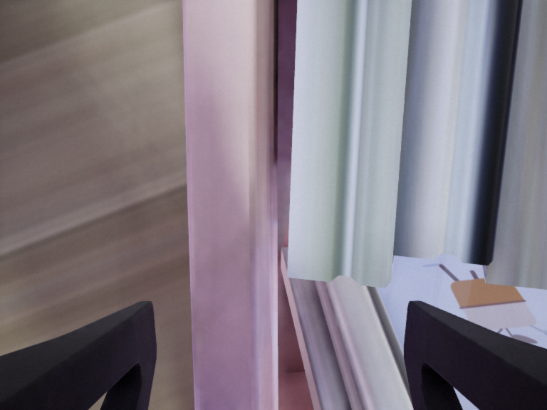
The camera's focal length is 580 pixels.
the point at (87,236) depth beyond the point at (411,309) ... 17.3 cm.
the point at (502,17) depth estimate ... 11.0 cm.
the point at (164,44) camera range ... 28.1 cm.
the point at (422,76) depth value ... 11.6 cm.
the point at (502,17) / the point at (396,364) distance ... 14.5 cm.
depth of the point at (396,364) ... 21.9 cm.
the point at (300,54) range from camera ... 11.1 cm.
